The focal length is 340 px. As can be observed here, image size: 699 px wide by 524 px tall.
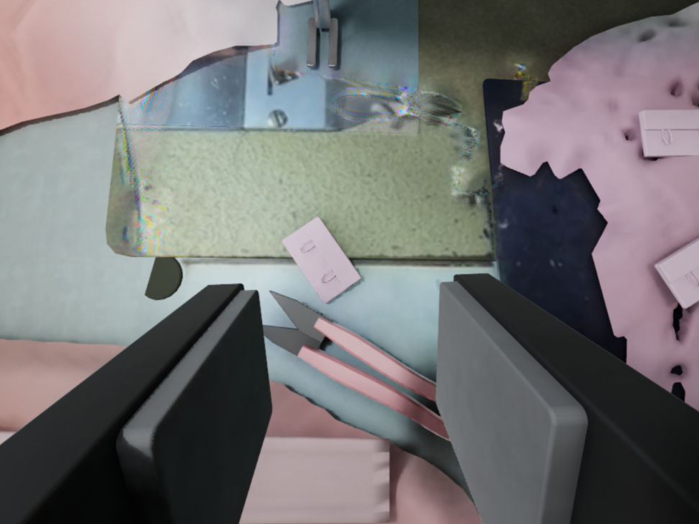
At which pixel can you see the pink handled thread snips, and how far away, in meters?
(306,326), 0.141 meters

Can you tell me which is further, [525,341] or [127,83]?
[127,83]

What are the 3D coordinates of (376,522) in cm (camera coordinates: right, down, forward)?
(1.0, 9.1, 11.8)

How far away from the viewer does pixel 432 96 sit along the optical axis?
0.16 meters

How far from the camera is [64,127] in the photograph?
0.527 ft

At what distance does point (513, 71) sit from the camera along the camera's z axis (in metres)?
0.16

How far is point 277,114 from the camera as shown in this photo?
0.16m

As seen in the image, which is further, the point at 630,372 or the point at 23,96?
the point at 23,96

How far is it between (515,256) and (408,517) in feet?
0.36

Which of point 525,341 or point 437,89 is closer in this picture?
point 525,341

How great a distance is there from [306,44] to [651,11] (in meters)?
0.17

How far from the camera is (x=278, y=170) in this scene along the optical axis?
156 mm

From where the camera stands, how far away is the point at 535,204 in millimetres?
150

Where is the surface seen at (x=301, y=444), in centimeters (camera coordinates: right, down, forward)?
(-1.7, 6.5, 12.1)

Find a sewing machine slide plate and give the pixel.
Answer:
(198, 99)

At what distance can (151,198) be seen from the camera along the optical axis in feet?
0.51

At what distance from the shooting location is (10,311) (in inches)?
5.87

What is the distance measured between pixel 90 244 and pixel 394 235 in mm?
135

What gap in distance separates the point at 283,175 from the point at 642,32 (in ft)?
0.59
